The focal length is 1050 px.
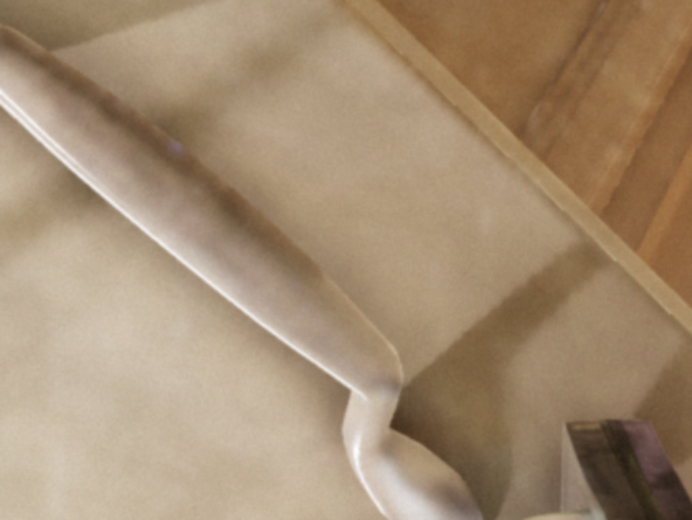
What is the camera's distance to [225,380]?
0.147 meters

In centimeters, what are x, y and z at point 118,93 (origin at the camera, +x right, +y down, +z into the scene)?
(-3.2, -2.3, 15.2)

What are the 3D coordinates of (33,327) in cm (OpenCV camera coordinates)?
(-4.0, 0.9, 13.7)

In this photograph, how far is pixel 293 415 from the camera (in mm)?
150

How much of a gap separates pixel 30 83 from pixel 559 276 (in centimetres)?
9.6

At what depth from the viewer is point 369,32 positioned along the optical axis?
177 mm

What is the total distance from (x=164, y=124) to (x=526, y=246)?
0.212 ft

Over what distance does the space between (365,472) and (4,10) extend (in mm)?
81

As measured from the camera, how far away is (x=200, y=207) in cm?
12.5

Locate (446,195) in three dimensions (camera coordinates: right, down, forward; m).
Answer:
(0.017, -0.011, 0.175)

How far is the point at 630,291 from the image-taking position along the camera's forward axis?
18.8 cm

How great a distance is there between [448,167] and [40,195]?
0.067m

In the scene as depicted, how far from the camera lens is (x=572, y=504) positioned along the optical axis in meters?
0.153

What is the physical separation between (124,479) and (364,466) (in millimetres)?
33

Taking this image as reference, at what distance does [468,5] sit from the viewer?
49.8 cm

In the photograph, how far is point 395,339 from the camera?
162 mm

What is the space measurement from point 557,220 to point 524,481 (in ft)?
0.156

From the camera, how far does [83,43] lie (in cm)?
15.2
